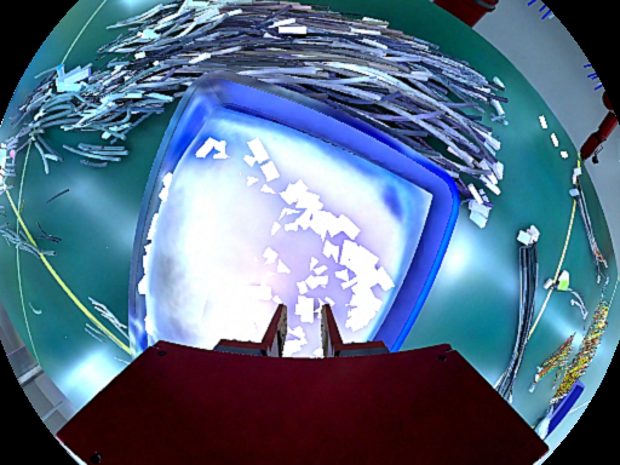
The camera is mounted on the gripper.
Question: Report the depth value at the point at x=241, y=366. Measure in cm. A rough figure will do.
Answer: ~8 cm

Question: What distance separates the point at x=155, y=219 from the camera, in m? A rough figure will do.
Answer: ~0.17 m

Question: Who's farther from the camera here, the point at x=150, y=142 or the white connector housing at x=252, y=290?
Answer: the point at x=150, y=142

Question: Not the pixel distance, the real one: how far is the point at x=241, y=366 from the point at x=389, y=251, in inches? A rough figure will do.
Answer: ~6 in

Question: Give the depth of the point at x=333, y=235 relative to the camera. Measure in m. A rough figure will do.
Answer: ~0.18 m

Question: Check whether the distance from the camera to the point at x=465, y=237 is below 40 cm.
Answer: yes

